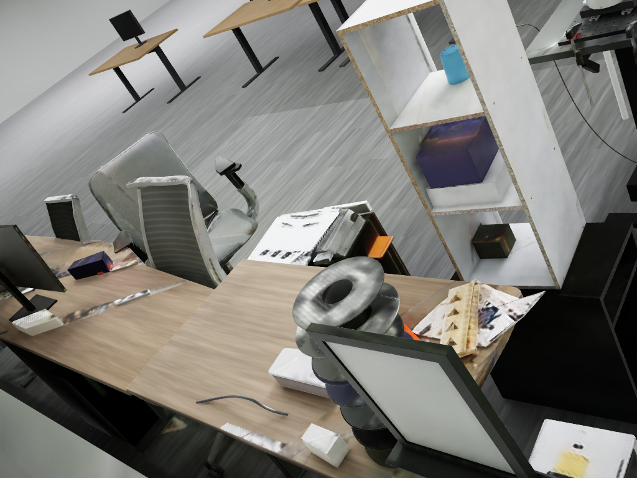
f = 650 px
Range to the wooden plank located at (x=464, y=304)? approximately 5.4 ft
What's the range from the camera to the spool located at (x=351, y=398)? approximately 4.3 ft
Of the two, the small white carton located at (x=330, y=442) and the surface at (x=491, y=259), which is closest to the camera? the small white carton located at (x=330, y=442)
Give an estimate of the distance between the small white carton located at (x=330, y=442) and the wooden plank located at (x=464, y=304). approximately 1.6 ft
